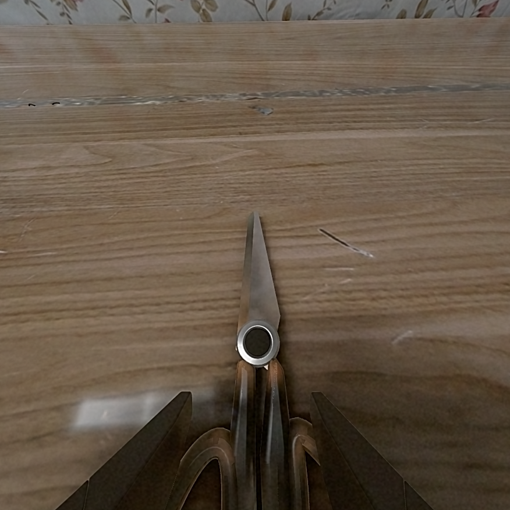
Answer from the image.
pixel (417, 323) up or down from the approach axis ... Up.
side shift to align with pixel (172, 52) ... Left: 4.8 in.
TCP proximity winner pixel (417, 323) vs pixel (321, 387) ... Pixel (321, 387).
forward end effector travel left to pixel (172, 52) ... 9.8 in.
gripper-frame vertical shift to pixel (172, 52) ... Up: 12.8 in.
